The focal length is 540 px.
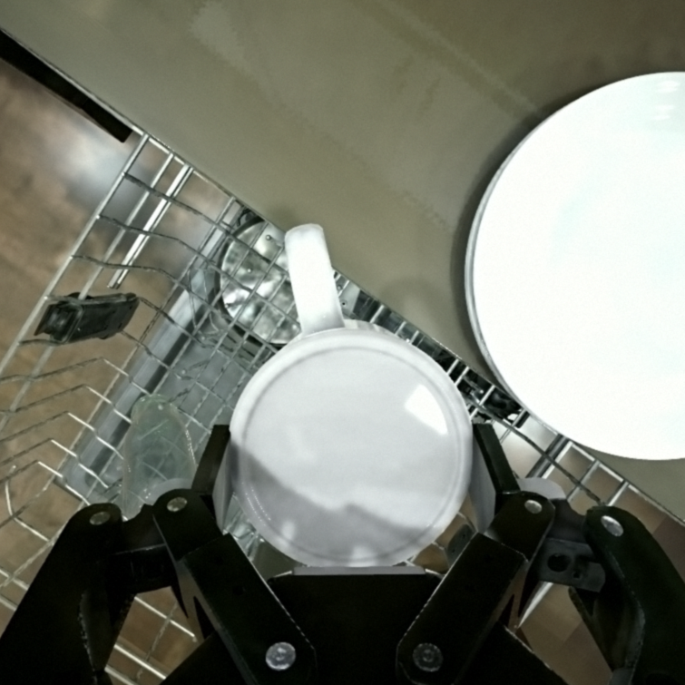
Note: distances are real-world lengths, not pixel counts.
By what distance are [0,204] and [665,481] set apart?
1371 mm

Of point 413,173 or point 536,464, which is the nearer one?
point 413,173

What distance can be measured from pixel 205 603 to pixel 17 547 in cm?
146.6

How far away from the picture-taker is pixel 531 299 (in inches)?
11.75

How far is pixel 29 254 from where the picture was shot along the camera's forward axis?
48.51 inches

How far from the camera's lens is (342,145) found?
31.7 cm

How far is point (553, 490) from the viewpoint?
15.4 centimetres

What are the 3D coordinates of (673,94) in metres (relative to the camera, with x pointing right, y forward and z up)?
(0.170, 0.280, 0.127)

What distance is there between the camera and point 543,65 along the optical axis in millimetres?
312

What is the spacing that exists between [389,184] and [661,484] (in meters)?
0.246

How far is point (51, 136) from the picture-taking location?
1.208 metres

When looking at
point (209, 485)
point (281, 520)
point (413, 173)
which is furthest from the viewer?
point (413, 173)

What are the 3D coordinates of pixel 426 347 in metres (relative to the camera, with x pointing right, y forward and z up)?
(0.165, 1.065, -0.009)

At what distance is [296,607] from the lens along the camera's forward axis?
0.379 feet

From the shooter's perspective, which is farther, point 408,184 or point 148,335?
point 148,335

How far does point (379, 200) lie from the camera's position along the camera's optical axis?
319 millimetres
